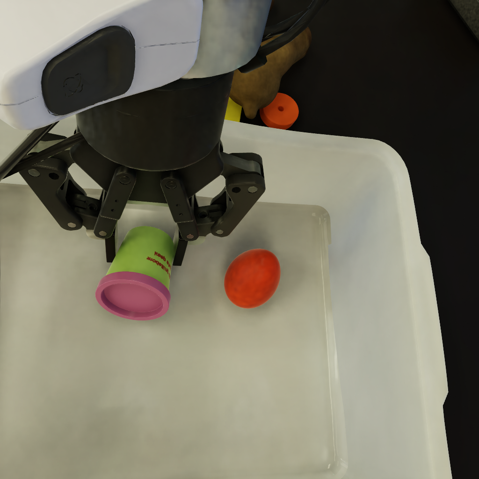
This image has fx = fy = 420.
Input: Let's figure out how wide the red ball is.
Output: 5.0 cm.
Input: In this picture, how far from the camera is the red ball?
Output: 30.6 cm.
